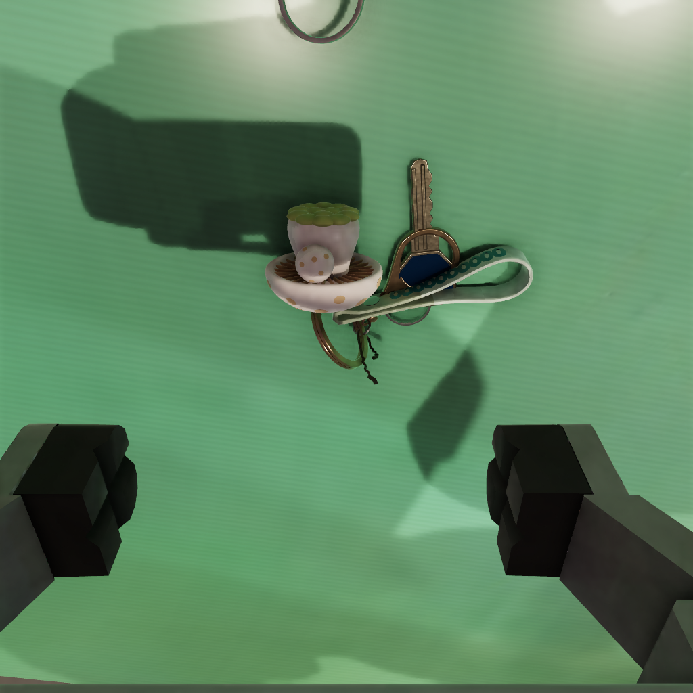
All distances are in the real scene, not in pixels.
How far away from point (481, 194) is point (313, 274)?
0.231ft

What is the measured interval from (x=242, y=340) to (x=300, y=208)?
0.07 meters

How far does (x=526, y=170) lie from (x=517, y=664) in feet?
1.03

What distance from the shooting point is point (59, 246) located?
0.23 metres

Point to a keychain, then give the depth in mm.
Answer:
(318, 237), 198 mm

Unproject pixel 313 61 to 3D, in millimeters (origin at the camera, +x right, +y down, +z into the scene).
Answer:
(-11, -92, 197)

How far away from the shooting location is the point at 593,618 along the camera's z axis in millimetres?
360

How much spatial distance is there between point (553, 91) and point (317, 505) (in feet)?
0.69

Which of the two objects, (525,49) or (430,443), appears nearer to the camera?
(525,49)

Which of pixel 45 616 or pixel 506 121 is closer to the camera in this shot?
pixel 506 121

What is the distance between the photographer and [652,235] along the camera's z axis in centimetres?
23.0

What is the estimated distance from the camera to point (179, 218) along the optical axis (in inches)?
8.89

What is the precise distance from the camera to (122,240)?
0.23 metres

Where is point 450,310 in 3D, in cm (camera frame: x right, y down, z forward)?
(4.2, -1.5, 24.7)

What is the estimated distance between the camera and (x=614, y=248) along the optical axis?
23.3 centimetres

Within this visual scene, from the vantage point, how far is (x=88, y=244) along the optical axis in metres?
0.23

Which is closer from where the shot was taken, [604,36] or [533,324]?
[604,36]

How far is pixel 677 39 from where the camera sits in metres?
0.19
